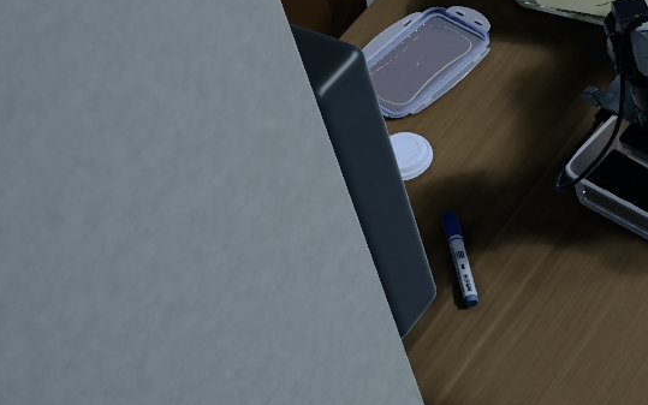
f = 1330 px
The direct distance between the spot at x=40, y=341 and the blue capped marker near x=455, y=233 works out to 41.2 inches.
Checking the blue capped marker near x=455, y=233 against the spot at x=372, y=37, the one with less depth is the blue capped marker near x=455, y=233.
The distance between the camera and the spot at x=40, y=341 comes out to 27.2 inches.
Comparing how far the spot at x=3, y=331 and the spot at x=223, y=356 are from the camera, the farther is the spot at x=223, y=356.
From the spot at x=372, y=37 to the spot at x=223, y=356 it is 48.5 inches.
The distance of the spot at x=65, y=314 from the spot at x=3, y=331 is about 1.6 inches.
